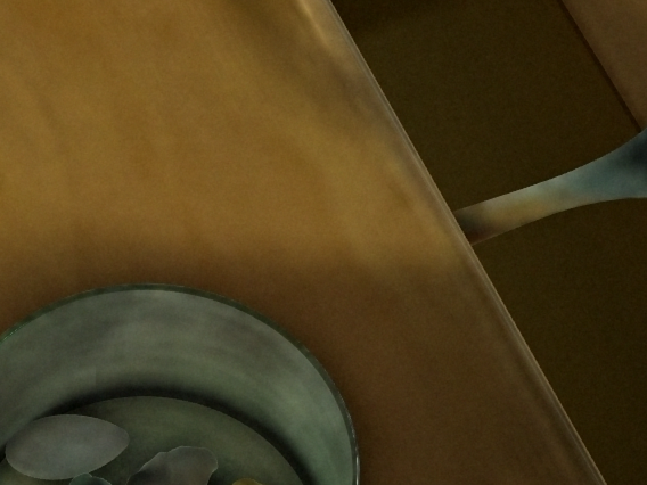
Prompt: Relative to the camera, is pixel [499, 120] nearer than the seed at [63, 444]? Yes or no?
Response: No.

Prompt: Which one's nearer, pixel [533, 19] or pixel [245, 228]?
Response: Pixel [245, 228].

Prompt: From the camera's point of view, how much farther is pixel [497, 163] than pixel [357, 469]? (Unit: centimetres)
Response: 26.8 cm.

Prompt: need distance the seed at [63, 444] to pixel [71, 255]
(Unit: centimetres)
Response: 3.8 cm.

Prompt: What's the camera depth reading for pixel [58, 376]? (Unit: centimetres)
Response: 55.8 cm.

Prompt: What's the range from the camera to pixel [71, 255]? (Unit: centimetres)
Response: 58.0 cm.

